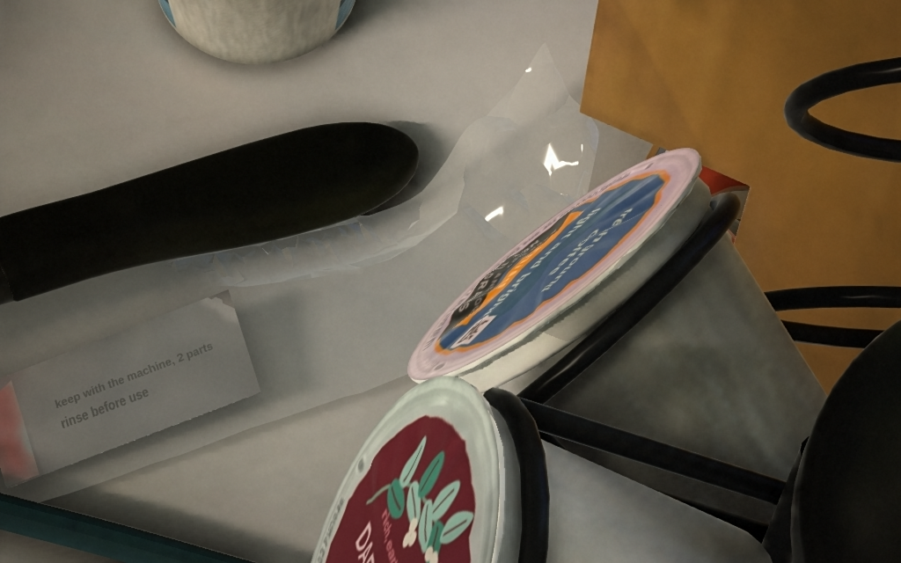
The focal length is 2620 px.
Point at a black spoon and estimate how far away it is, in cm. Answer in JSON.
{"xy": [255, 208], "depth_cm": 67.2}
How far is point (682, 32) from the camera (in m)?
0.525
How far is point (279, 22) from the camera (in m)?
0.700
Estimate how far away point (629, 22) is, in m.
0.530
